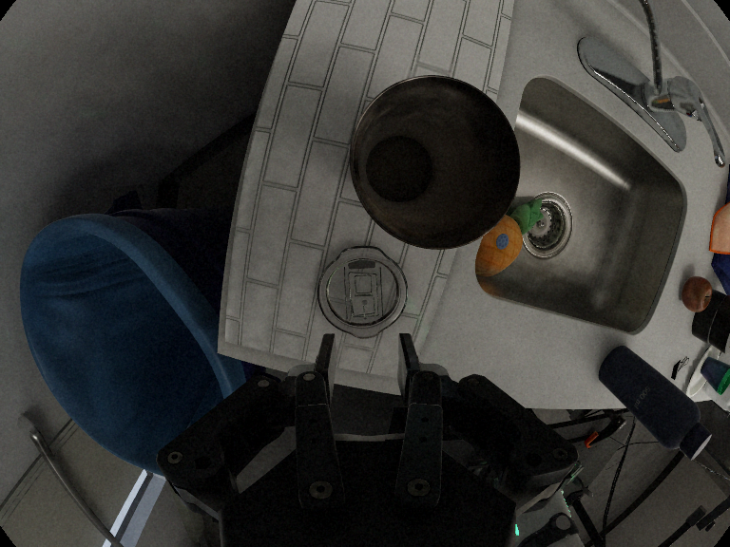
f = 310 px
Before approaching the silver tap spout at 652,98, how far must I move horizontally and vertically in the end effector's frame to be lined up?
14.2 inches right / 9.3 inches up.
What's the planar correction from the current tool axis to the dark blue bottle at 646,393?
14.9 inches right / 5.6 inches down.
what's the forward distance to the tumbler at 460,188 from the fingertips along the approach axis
2.5 inches.
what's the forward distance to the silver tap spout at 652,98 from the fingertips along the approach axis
4.9 inches.
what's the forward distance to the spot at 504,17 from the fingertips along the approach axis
5.6 inches.
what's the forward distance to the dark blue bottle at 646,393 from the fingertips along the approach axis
2.3 inches.
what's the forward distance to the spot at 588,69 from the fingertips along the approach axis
5.9 inches.
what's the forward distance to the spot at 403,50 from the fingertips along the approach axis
5.5 inches.
